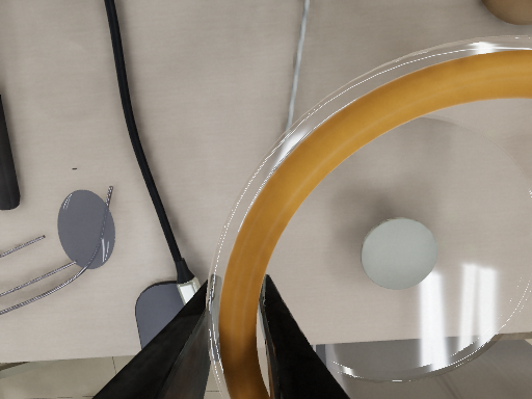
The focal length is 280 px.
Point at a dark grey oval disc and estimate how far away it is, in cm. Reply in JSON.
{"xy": [94, 249], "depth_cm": 15.9}
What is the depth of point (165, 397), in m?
0.061
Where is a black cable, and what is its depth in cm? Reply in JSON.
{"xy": [184, 284], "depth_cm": 15.6}
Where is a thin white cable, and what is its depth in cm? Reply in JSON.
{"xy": [293, 103], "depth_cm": 14.3}
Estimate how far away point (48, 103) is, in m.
0.150
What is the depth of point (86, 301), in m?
0.171
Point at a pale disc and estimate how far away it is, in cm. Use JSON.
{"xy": [404, 264], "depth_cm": 13.7}
